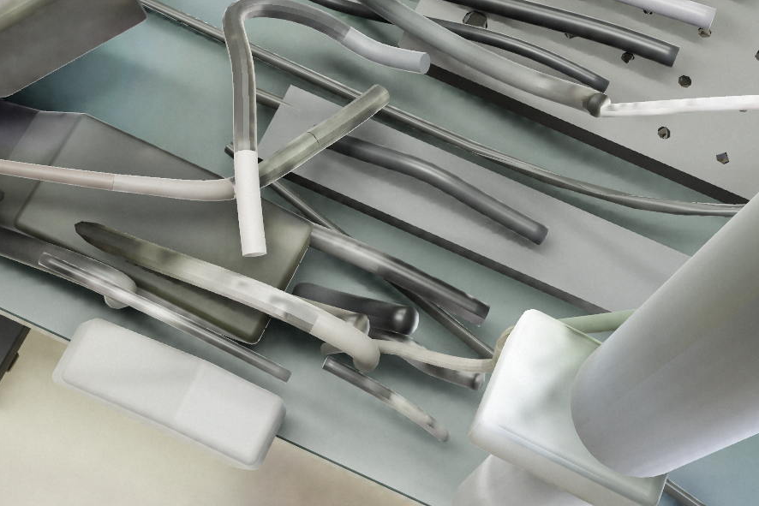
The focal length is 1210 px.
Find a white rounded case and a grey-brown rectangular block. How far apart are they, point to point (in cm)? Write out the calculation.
White rounded case: pixel (176, 383), depth ≈ 40.3 cm
Grey-brown rectangular block: pixel (72, 14), depth ≈ 40.3 cm
Difference across the image ≈ 12.8 cm
Depth difference = 40.3 - 40.3 = 0.0 cm
Distance = √(difference across the image² + depth difference²) = √(12.8² + 0.0²) = 12.8 cm
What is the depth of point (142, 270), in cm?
42.5
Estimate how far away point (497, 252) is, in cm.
46.8
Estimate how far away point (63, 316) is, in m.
0.459
